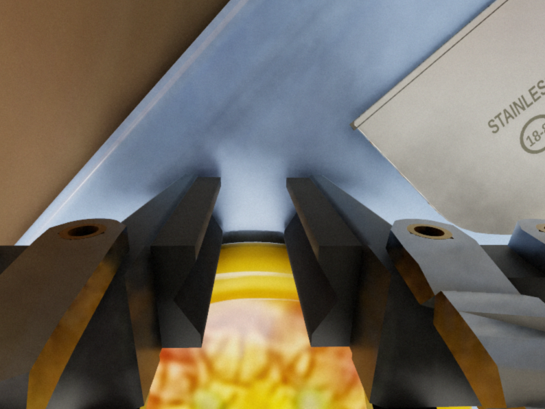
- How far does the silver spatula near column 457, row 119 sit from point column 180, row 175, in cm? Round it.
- 9 cm
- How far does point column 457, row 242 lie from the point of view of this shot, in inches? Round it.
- 2 in
